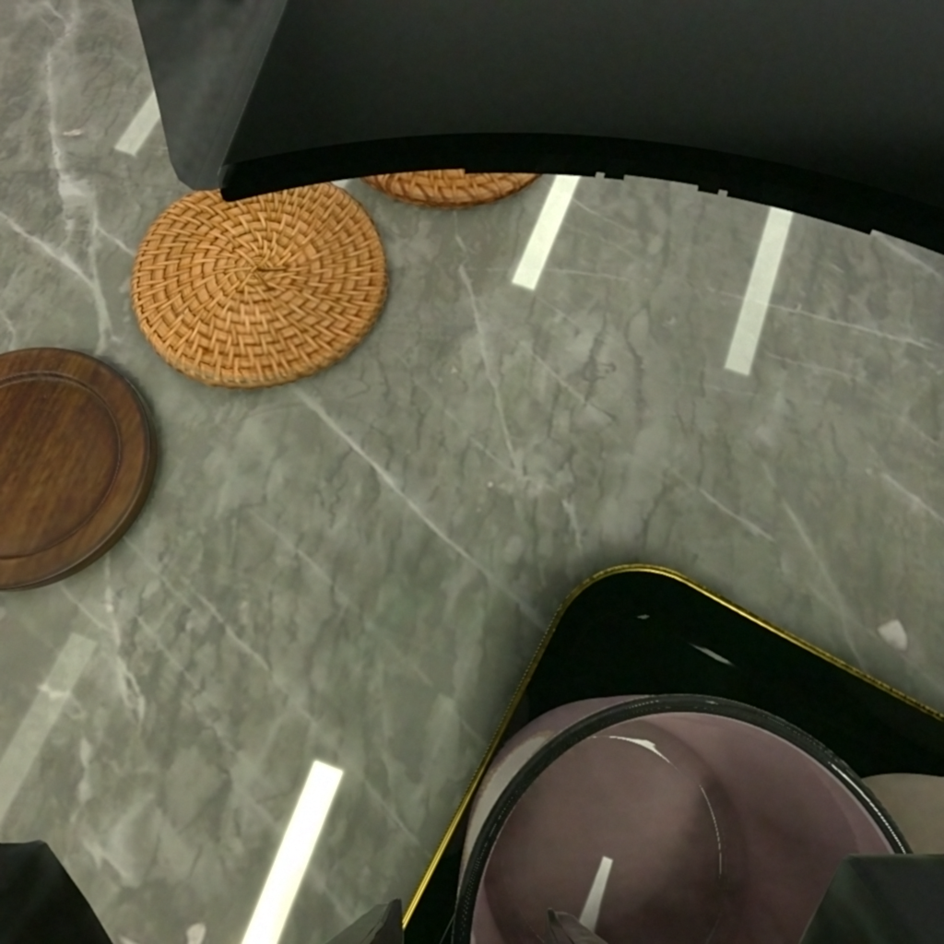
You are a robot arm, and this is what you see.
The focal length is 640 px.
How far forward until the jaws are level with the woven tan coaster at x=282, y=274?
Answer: 7 in
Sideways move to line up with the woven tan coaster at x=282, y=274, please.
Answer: left 3 in
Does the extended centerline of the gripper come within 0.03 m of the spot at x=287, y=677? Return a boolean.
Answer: false
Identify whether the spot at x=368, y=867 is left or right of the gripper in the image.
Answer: left
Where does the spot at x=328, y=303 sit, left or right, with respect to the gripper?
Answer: left
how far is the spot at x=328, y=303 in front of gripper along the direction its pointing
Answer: 7 in
